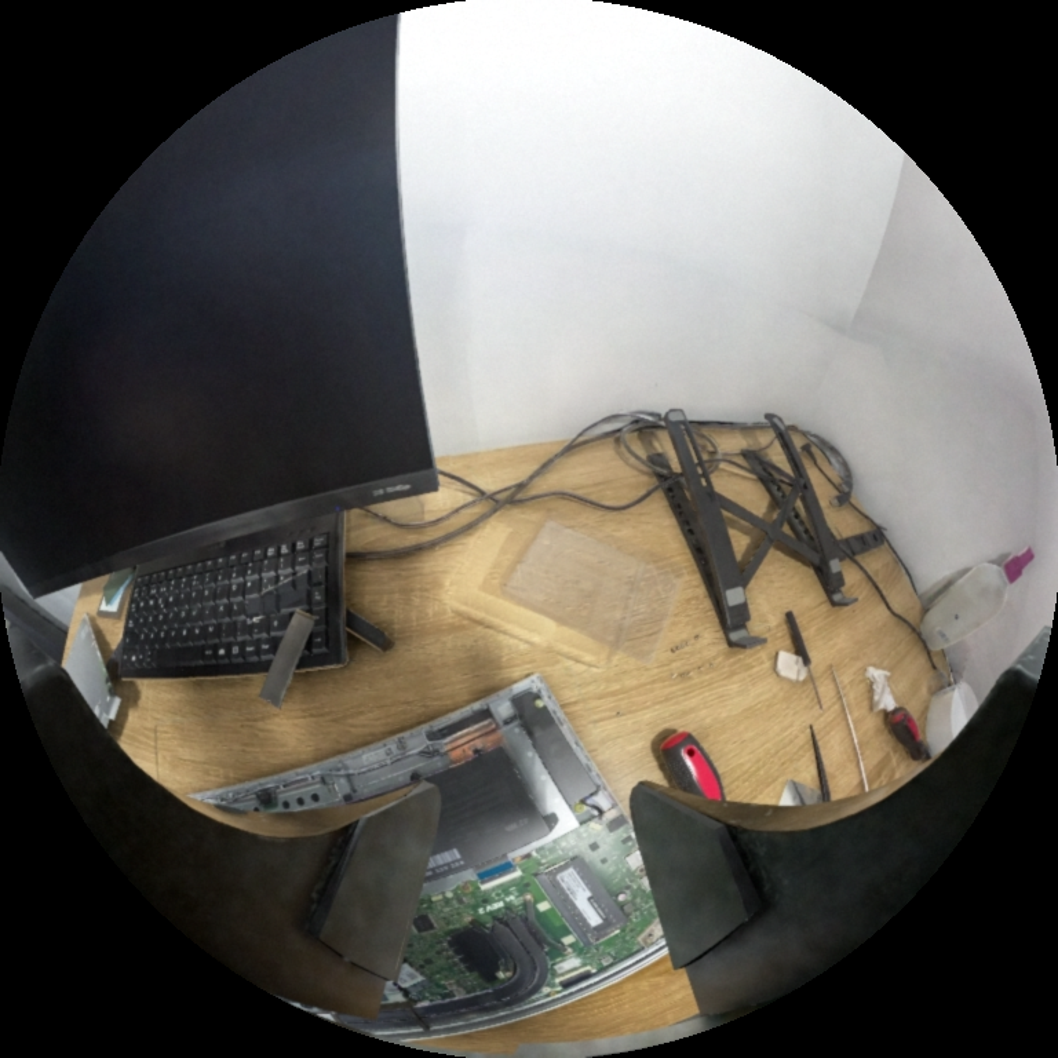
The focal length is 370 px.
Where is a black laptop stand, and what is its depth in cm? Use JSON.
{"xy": [714, 543], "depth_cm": 29.2}
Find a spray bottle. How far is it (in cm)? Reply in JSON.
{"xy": [930, 628], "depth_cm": 24.2}
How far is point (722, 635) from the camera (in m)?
0.278
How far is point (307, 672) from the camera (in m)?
0.247
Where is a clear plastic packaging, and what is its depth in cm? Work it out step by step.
Location: (576, 568)
Edge pixels: (518, 549), (673, 618)
Apparent span = sqrt((673 - 518)^2 + (618 - 549)^2) = 170 px
Physical span: about 14.6 cm
Distance from the camera = focal length * physical span / apparent span = 370 * 14.6 / 170 = 31.8 cm
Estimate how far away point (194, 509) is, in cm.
17.5
